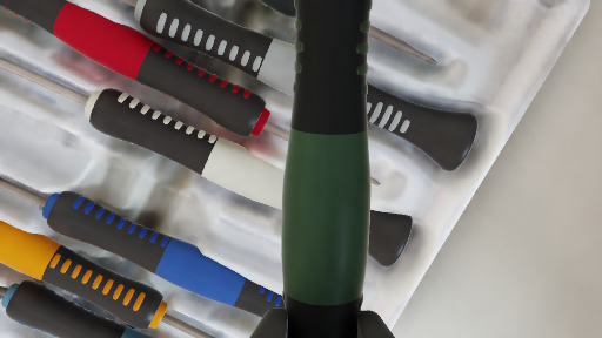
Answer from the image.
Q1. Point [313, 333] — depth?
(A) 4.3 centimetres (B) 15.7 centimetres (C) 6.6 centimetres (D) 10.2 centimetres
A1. (D) 10.2 centimetres

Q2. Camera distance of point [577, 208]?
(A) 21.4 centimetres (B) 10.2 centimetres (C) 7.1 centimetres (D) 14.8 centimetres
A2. (A) 21.4 centimetres

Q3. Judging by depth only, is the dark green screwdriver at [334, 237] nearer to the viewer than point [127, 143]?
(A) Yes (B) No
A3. (A) Yes

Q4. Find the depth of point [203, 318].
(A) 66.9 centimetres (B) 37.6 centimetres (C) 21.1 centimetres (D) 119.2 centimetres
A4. (C) 21.1 centimetres

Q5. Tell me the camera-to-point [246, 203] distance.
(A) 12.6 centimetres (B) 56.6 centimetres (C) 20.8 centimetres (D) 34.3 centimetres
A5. (C) 20.8 centimetres

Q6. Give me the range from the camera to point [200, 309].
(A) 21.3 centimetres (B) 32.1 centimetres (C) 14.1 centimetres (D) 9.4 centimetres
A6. (A) 21.3 centimetres

